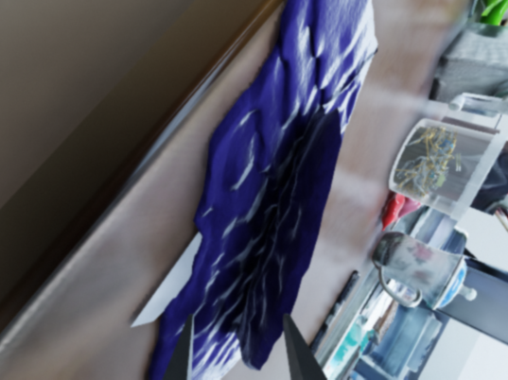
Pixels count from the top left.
end effector tip to the purple cloth at pixel [249, 244] distance: 51 millimetres
the black pen at pixel [337, 309] forward separation from the jaw tips along the tool axis: 216 millimetres
TCP advance needed to reach the white mug at pixel [402, 265]: 266 millimetres
side offset from the jaws to the black pen at pixel [337, 309]: 152 millimetres to the right
